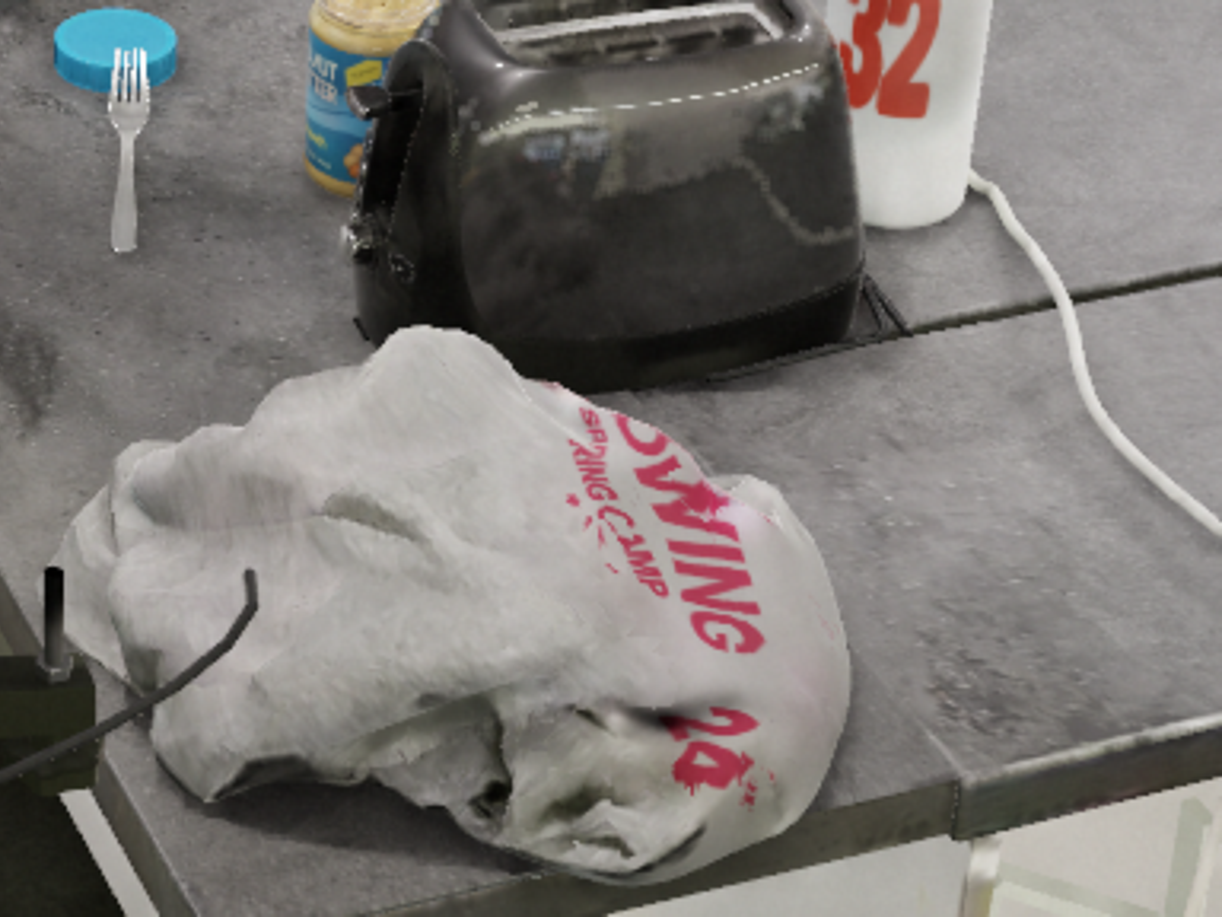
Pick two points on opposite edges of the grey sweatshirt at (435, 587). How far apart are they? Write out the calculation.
Actual size ≈ 37.7 cm
Endpoints: (79, 515), (849, 672)
Size in pixels = √((849 - 79)² + (672 - 515)²) = 786 px
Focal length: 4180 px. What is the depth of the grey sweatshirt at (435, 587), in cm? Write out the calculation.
Distance from the camera = focal length × actual size / size in pixels = 4180 × 37.7 / 786 = 200.5 cm
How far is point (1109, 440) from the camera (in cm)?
221.0
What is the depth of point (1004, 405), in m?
2.234
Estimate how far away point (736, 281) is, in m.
2.204
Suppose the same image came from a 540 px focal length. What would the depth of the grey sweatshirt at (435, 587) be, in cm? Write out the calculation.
Distance from the camera = focal length × actual size / size in pixels = 540 × 37.7 / 786 = 25.9 cm
